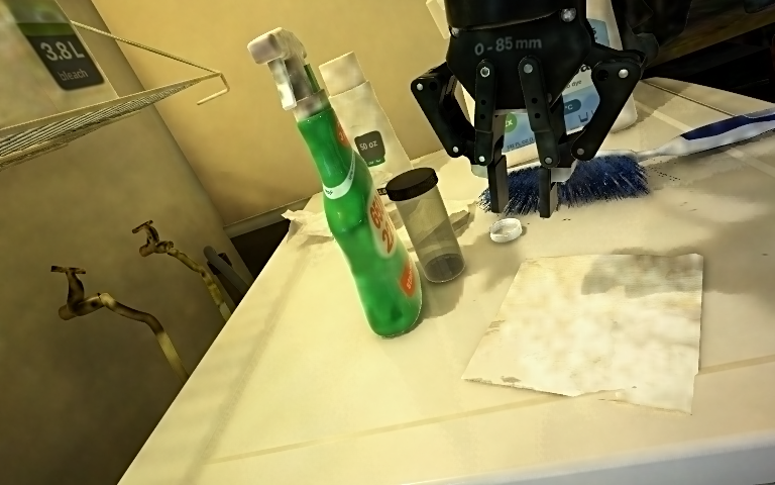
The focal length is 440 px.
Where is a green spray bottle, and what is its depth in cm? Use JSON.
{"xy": [340, 167], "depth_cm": 37.1}
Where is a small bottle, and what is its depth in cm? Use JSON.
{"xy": [417, 218], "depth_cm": 41.3}
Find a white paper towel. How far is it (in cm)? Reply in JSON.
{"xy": [595, 341], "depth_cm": 30.5}
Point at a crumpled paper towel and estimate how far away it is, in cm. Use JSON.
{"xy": [297, 225], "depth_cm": 67.5}
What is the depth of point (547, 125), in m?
0.257
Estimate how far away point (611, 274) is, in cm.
35.3
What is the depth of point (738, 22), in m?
1.083
